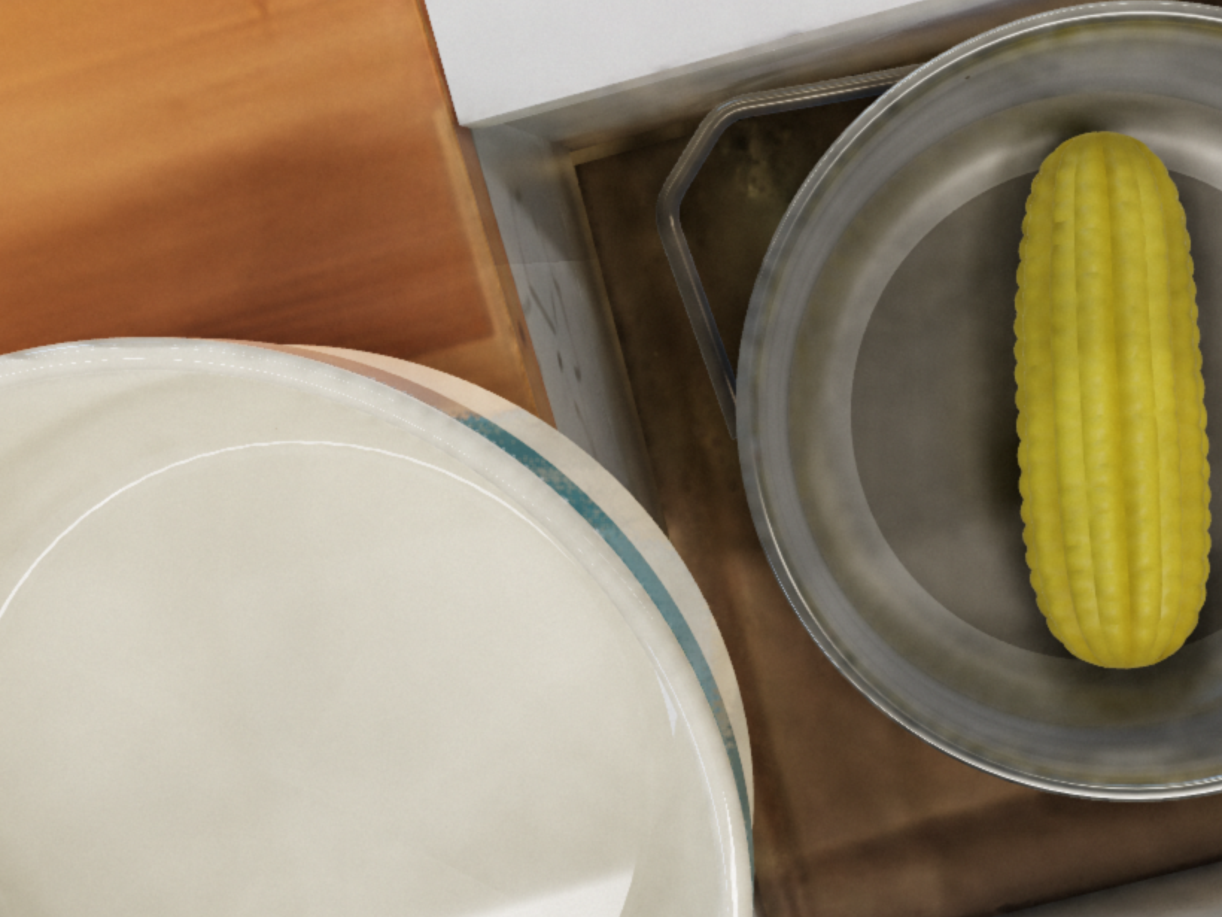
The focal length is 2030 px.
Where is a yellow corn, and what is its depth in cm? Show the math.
Location: (1105, 209)
Edges: (1096, 131), (1124, 667)
Size in pixels = √((1124 - 1096)² + (667 - 131)²) = 537 px
Physical size ≈ 9.0 cm
Distance = focal length × physical size / size in pixels = 2030 × 9.0 / 537 = 34.0 cm
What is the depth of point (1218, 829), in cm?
36.2
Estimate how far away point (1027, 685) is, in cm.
36.6
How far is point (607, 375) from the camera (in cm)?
34.9
